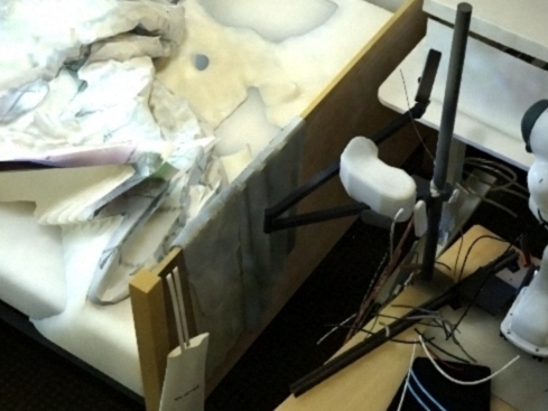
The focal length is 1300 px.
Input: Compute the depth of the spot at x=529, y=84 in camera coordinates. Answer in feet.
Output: 10.8
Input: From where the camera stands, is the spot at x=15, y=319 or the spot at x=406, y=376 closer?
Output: spot at x=406, y=376
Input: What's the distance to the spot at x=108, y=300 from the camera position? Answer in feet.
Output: 11.2
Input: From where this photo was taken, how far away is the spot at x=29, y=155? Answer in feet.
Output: 12.1
